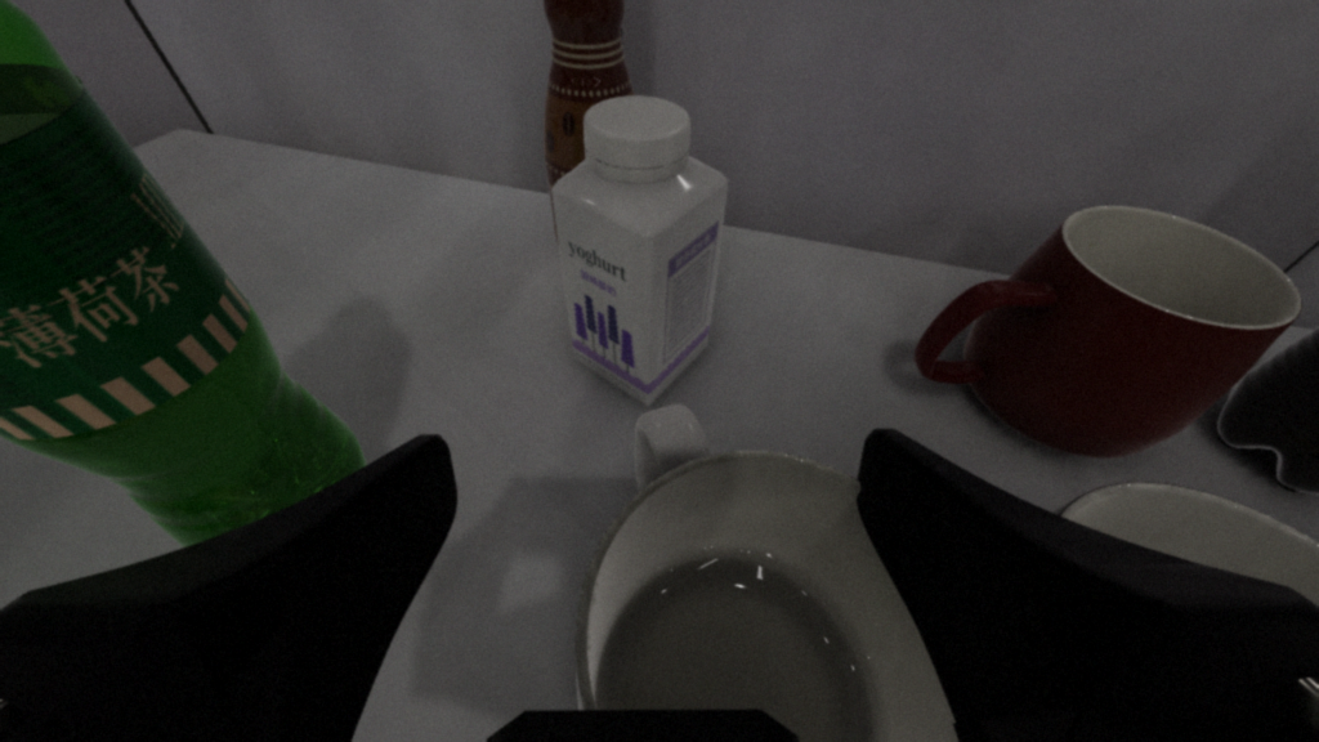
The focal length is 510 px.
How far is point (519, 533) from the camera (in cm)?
20.5
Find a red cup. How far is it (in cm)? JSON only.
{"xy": [1087, 332], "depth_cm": 19.6}
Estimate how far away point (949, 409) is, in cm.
25.4
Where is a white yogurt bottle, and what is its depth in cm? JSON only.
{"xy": [642, 175], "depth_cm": 17.9}
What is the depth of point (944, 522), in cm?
9.1
